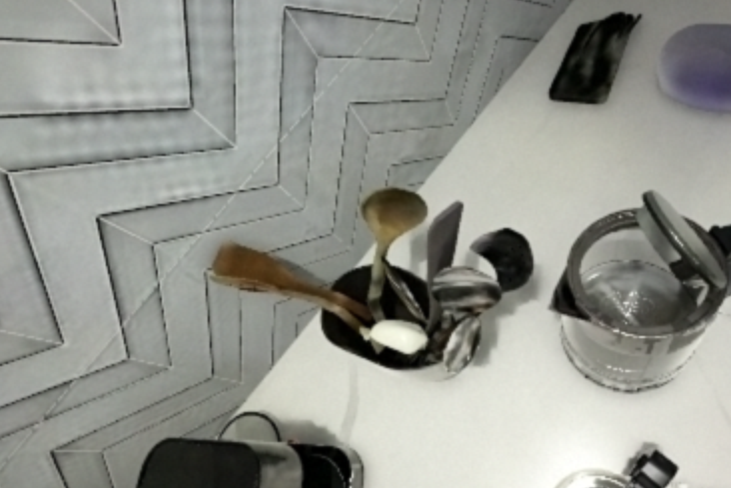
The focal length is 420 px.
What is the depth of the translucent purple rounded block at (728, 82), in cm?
56.9
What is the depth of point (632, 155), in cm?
67.3
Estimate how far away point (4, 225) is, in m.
0.388
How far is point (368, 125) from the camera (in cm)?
63.3
